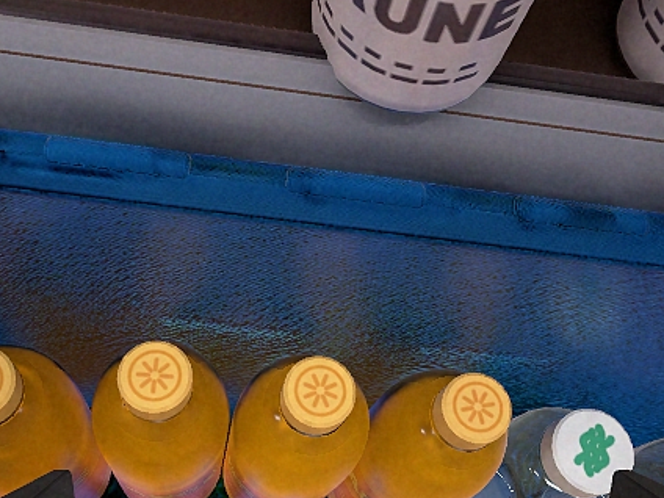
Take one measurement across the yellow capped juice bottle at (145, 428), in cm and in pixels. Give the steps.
Real size: about 6.2 cm
Edges: (92, 428), (228, 428)
Size in the image = 228 - 92 = 136 px
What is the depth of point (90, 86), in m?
0.283
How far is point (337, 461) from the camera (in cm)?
37.5
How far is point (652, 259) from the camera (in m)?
0.298
